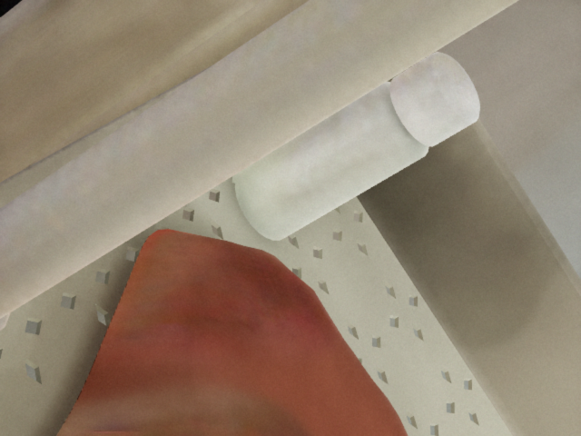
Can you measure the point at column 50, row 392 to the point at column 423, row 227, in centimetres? 15.2 cm.
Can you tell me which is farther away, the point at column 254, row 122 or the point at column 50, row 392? The point at column 50, row 392.
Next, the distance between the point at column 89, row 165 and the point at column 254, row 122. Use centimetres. 2.7 cm.
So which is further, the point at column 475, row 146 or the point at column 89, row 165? The point at column 475, row 146.
